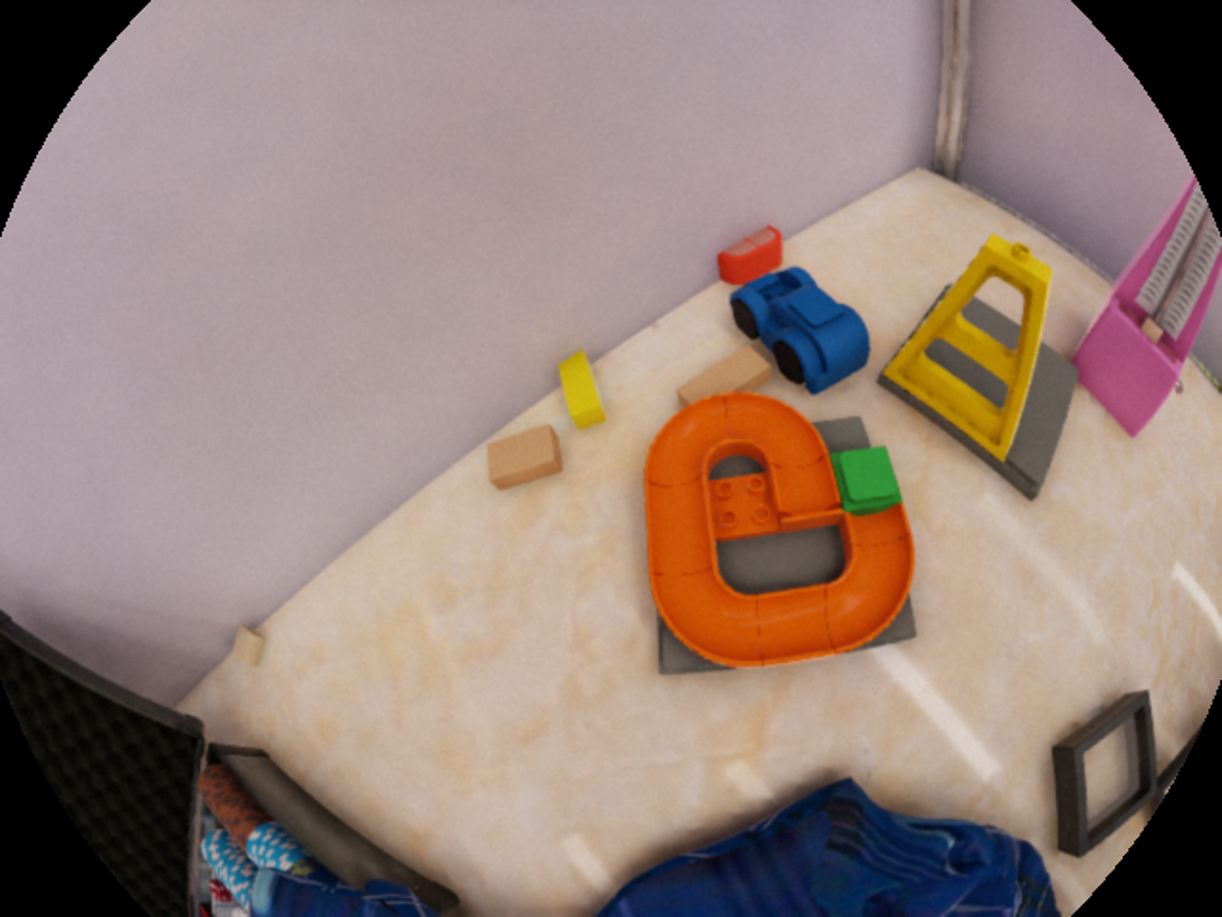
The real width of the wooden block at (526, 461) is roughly 32 millimetres.
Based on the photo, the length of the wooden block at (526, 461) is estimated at 47 millimetres.
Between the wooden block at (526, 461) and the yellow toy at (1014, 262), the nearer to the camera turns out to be the yellow toy.
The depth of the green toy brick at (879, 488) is 186 millimetres.
